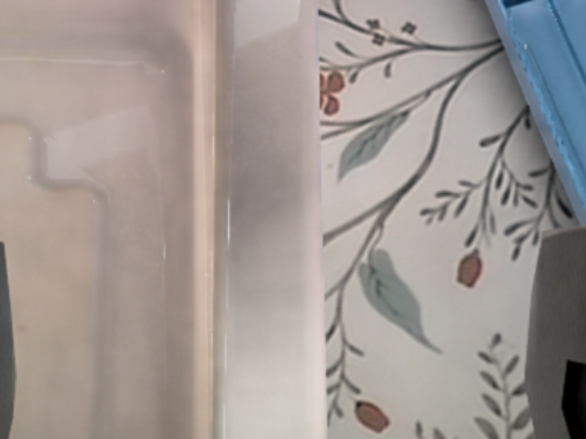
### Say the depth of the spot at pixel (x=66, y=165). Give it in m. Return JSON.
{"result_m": 0.310}

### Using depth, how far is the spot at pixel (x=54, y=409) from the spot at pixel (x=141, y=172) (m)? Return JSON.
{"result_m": 0.071}

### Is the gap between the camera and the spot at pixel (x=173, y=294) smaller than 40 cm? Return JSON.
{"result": true}

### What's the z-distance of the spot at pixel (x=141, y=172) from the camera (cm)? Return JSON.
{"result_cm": 31.0}

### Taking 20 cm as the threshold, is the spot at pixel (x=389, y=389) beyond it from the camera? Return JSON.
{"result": true}

